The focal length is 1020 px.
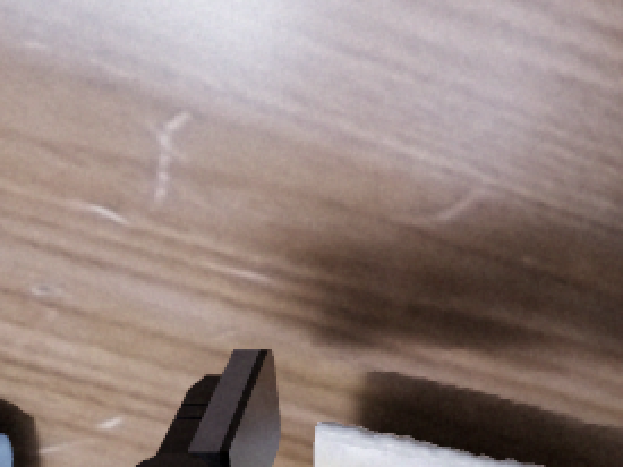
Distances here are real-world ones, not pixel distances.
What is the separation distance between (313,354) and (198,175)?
0.047 m

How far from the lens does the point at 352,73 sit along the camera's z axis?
20.2 cm

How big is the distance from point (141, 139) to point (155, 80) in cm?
1.3

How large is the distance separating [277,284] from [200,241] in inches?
0.72

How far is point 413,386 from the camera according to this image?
23.0 cm

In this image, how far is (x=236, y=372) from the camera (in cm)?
18.8

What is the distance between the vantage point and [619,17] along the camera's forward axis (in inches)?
7.45

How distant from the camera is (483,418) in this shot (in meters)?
0.231

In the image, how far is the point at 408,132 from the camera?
0.205 metres

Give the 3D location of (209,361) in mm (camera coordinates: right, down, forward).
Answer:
(-22, 29, 234)

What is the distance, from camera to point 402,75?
0.201 metres

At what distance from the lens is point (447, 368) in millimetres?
226

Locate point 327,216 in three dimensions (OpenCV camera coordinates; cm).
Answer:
(0.4, -0.3, 21.5)

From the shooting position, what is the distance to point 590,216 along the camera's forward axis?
0.206 meters

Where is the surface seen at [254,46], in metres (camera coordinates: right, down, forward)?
(-0.010, -0.036, 0.203)

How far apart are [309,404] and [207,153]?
63mm
